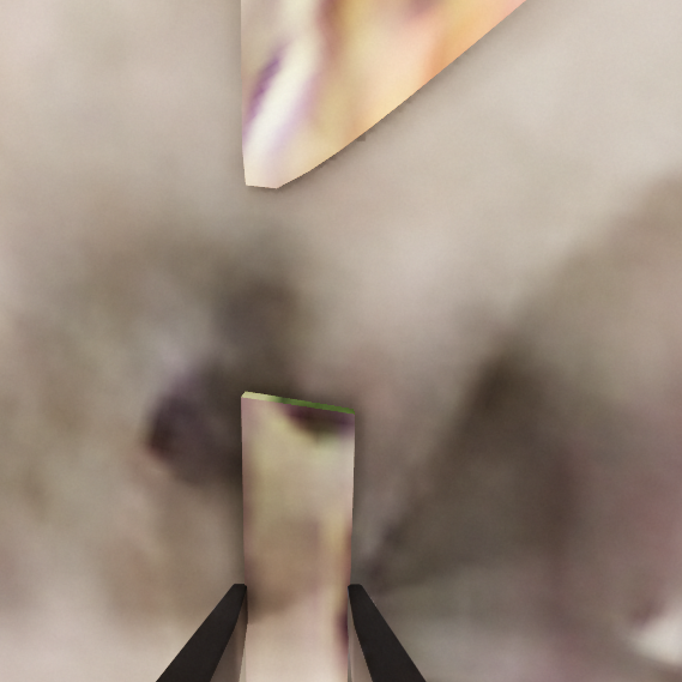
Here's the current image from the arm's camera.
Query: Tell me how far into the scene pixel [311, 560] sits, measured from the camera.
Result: ~3.6 inches
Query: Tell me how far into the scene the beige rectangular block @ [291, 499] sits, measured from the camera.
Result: ~3.5 inches
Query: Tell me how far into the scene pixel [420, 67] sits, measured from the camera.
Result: ~2.7 inches
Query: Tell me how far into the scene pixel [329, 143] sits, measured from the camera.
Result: ~3.0 inches
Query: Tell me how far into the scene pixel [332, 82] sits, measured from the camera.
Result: ~2.7 inches
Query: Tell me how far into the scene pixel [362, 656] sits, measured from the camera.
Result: ~2.9 inches
